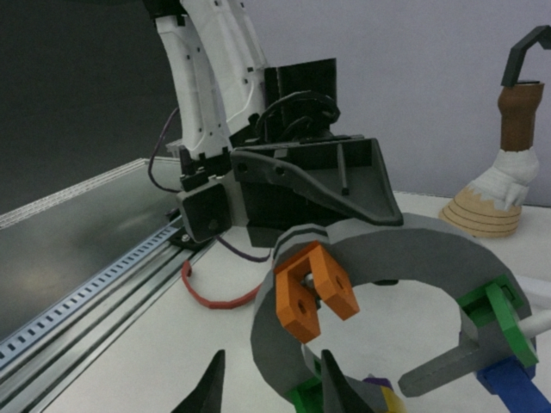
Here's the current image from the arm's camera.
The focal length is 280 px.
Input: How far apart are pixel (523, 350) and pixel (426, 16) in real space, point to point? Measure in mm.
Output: about 610 mm
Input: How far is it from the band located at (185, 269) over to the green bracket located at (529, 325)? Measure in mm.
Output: about 384 mm
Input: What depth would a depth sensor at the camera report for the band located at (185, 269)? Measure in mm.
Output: about 413 mm
